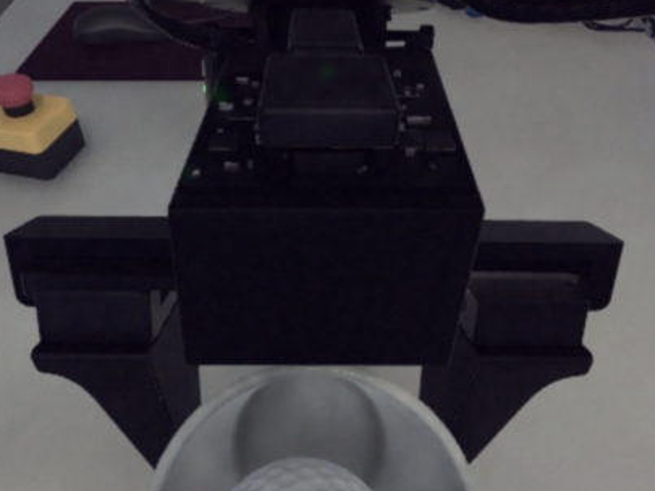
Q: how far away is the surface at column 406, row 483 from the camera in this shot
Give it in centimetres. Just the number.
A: 17.5
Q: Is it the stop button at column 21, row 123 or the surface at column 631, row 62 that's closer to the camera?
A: stop button at column 21, row 123
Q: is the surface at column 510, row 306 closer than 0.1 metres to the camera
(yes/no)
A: no
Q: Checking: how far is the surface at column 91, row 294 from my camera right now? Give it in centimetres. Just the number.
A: 12.9
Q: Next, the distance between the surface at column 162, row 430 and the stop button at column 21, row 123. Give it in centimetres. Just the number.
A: 45.2
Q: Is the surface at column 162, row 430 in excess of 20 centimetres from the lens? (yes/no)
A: no
